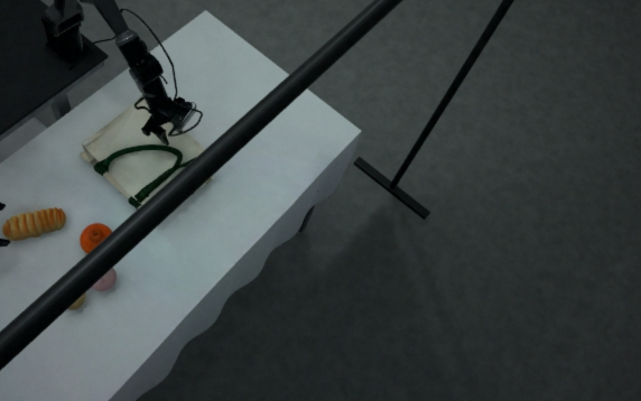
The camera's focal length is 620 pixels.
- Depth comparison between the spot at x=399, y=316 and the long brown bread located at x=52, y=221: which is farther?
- the spot at x=399, y=316
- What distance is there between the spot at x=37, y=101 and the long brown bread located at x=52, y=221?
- about 35 cm
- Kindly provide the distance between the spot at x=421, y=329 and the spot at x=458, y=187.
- about 70 cm
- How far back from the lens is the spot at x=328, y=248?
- about 259 cm
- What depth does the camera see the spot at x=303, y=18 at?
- about 311 cm
